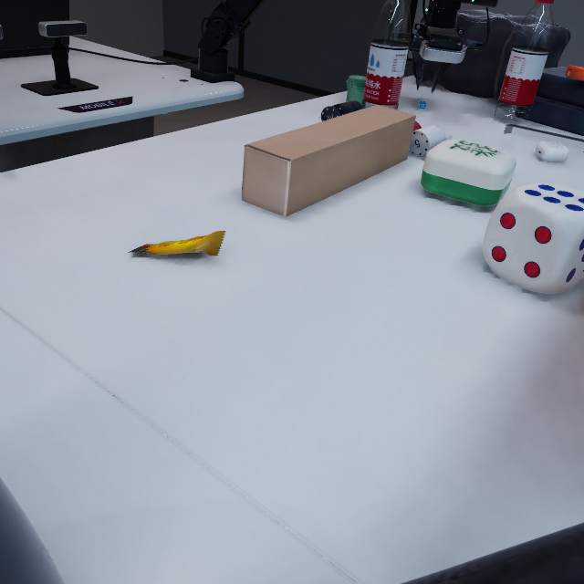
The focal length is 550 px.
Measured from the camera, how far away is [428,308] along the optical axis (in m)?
0.47

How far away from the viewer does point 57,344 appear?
1.299 ft

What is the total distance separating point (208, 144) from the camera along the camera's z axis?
31.50 inches

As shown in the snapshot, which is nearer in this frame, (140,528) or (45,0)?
(140,528)

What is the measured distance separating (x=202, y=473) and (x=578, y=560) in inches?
9.76

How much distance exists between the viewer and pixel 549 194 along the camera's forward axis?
505 mm

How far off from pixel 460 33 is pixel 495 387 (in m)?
0.83

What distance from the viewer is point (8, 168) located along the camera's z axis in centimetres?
96.2

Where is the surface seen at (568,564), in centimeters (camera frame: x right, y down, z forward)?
(4.7, 4.6, 9.2)

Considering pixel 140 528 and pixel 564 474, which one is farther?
pixel 564 474

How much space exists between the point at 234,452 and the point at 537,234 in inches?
13.02

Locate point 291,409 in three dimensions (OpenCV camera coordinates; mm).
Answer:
(0, 77, 360)

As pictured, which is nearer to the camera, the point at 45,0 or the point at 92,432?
the point at 92,432

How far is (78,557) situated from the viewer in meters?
0.27

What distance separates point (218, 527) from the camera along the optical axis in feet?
0.93

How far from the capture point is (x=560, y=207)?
48.0 centimetres

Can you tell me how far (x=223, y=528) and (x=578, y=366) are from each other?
30.0cm
